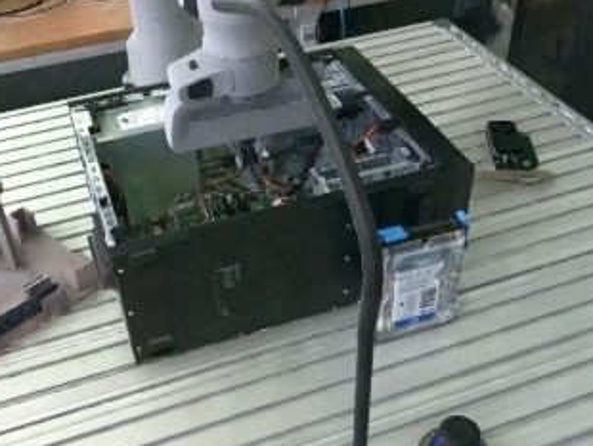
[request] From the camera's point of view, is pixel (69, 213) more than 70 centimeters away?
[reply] yes
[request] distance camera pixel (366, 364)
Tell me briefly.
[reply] Pixel (366, 364) sits 40.2 centimeters from the camera.
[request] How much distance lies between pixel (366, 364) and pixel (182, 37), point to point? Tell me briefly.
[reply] Pixel (366, 364) and pixel (182, 37) are 99.9 centimeters apart.
